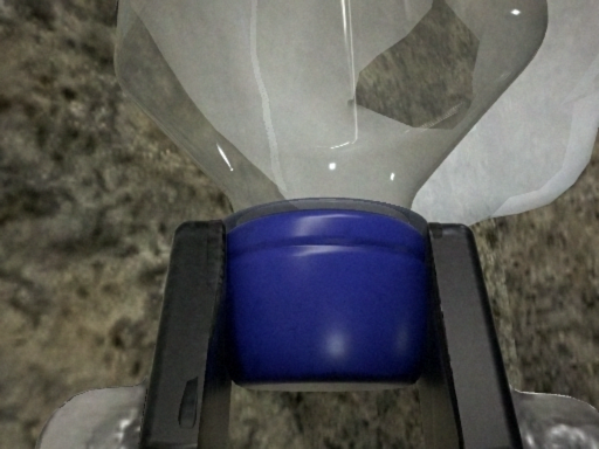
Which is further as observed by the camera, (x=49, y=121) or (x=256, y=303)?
(x=49, y=121)

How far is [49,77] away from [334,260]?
5.27 inches

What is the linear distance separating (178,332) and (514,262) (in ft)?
0.824

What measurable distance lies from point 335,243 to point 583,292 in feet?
0.740

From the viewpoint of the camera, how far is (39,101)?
180mm

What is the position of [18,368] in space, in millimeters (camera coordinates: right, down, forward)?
(-70, 36, 161)

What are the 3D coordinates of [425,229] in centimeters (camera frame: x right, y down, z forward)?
(1.8, 0.1, 9.4)

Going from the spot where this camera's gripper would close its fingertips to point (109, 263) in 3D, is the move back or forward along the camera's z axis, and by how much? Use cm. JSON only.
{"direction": "forward", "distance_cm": 8.1}

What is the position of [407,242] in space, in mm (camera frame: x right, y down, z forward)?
(15, 2, 88)

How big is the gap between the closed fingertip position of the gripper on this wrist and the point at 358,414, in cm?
14.2

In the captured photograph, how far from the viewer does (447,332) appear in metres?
0.078

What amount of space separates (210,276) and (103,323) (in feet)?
0.340

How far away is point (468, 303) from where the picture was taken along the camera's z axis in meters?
0.082

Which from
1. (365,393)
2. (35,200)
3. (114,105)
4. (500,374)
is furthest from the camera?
(365,393)

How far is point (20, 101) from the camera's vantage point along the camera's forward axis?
0.580ft

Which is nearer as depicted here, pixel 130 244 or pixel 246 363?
pixel 246 363

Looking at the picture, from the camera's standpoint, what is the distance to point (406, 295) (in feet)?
0.280

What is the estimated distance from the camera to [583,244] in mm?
277

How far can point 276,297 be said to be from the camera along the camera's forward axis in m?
0.083

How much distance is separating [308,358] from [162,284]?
0.389 feet

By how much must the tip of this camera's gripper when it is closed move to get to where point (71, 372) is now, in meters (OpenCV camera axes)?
(-0.063, 0.032, 0.068)

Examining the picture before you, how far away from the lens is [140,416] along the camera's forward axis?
0.074m

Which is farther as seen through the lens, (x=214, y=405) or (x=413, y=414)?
(x=413, y=414)

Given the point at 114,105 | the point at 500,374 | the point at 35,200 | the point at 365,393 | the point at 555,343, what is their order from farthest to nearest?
the point at 555,343 → the point at 365,393 → the point at 114,105 → the point at 35,200 → the point at 500,374

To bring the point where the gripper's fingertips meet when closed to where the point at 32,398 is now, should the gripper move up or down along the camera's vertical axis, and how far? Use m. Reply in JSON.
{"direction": "down", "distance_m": 0.037}

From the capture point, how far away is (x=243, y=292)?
0.282ft
